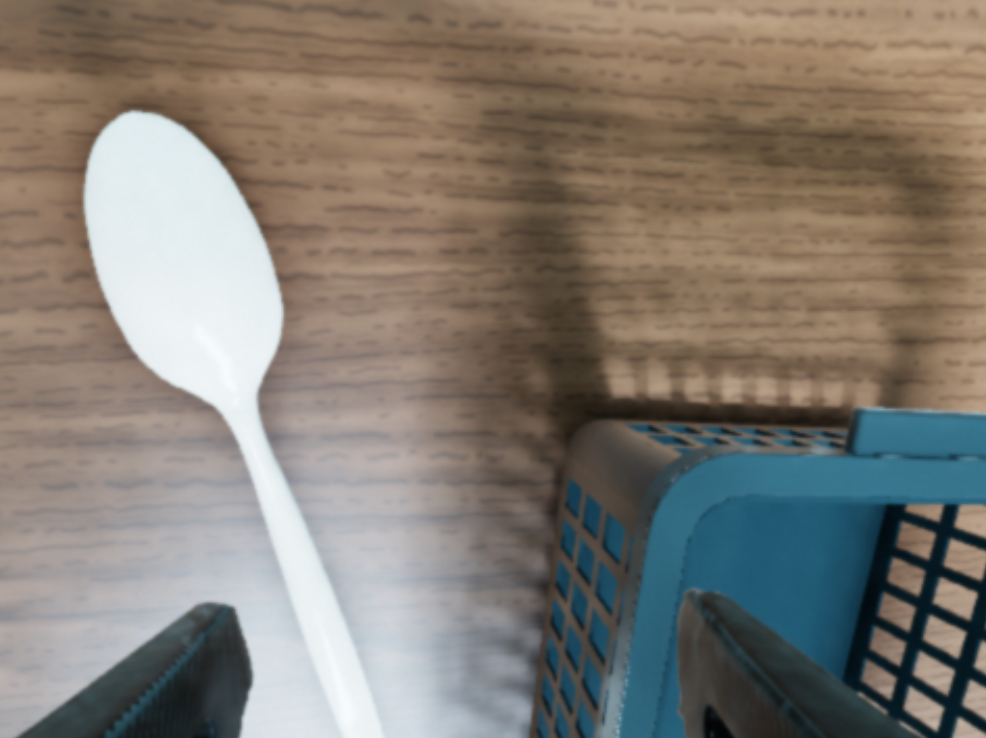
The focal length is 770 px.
What does the arm have to do, in the gripper's frame, to bring its fingertips to the white plastic spoon at pixel (178, 290)? A rough figure will do.
6 cm left, 2 cm up, 8 cm forward
Distance, please: fingertips to the point at (274, 244). A rough figure will do.
11 cm
Are my finger tips less than 20 cm off from the point at (292, 261)? Return a boolean.
true
